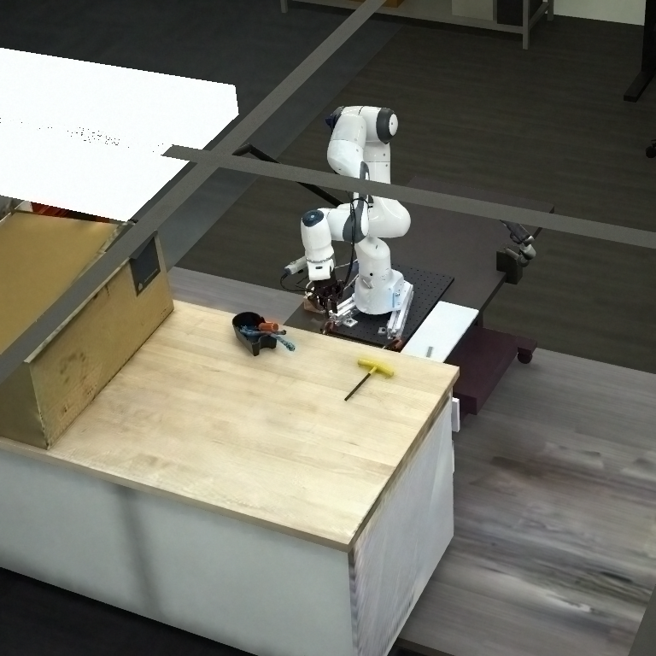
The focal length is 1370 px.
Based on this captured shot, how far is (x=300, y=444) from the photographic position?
4053mm

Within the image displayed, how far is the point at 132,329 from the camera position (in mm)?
4422

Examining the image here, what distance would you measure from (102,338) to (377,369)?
0.867m

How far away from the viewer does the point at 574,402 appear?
5.403 meters

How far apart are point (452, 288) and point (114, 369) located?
1256mm

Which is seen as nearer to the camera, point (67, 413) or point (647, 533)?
point (67, 413)

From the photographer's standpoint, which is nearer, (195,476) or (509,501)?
(195,476)

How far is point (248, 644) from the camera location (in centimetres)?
436.2

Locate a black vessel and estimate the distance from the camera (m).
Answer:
(240, 319), 4.506 m

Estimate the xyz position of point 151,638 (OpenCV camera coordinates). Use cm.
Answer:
(-59.5, 104.7, 461.3)

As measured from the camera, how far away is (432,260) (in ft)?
16.416

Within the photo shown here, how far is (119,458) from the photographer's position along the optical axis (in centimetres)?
406.7

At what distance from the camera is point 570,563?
15.536 feet

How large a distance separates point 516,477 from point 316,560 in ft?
4.487

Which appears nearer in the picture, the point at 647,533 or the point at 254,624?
the point at 254,624

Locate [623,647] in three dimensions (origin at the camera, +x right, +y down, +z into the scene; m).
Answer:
(0.955, 1.035, 4.429)

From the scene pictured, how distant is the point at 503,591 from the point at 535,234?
1.342m

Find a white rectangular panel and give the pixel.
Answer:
(442,327)

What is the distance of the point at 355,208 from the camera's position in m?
4.153
